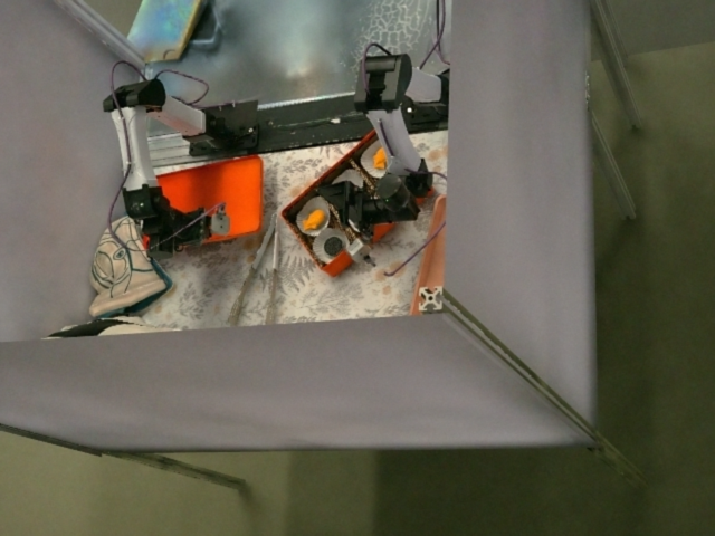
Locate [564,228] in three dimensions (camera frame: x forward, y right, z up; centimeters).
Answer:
(203.1, 40.0, 7.7)

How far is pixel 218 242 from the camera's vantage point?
2.630 metres

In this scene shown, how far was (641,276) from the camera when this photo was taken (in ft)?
9.715

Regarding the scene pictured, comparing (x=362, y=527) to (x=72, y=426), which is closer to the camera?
(x=72, y=426)

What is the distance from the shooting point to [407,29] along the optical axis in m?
2.604

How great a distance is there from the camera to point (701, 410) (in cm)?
278.5

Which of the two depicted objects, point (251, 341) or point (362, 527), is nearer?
point (251, 341)

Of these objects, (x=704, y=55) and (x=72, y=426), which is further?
(x=704, y=55)

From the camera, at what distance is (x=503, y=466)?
9.663 feet

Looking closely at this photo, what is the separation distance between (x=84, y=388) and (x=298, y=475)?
4.644 ft

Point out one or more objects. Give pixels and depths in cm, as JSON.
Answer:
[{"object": "orange rimmed cookie box", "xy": [330, 269], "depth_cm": 243.2}, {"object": "container", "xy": [317, 242], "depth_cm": 249.6}]

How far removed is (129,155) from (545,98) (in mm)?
913

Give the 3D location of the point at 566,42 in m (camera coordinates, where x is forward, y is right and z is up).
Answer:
(2.200, 0.438, 0.470)

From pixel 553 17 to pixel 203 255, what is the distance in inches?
41.55

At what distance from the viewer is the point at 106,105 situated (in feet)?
7.556

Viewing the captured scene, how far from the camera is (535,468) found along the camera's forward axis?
9.540 feet

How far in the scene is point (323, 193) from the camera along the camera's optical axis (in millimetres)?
2276

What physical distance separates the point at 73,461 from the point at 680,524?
1.958 metres
